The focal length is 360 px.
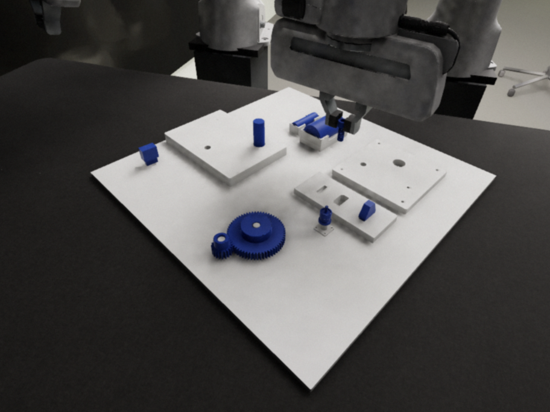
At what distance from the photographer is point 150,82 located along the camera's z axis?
0.701 m

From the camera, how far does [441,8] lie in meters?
0.686

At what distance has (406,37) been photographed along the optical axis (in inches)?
13.40

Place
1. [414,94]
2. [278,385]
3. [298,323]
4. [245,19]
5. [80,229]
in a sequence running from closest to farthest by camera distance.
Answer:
1. [278,385]
2. [298,323]
3. [414,94]
4. [80,229]
5. [245,19]

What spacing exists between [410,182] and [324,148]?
13.3 cm

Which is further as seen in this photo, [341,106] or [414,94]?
[341,106]

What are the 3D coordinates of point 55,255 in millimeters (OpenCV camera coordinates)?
(-231, 52, 381)

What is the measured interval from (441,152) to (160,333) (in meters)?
0.453

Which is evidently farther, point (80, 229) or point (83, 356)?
point (80, 229)

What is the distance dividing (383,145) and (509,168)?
180 mm

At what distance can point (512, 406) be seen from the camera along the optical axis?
278mm

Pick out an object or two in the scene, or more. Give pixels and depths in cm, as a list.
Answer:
- blue small peg (145,151): 47.1 cm
- blue toothed cylinder (225,248): 36.4 cm
- blue short cylinder (259,140): 49.4 cm
- blue toothed disc (263,247): 36.8 cm

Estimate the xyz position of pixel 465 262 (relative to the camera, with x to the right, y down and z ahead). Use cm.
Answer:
(20.1, 6.0, 37.9)

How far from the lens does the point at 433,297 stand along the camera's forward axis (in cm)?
34.8

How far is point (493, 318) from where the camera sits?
1.090 feet

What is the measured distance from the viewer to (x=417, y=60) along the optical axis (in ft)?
1.093

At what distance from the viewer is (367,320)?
0.322 m

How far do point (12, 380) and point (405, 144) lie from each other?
1.728 ft
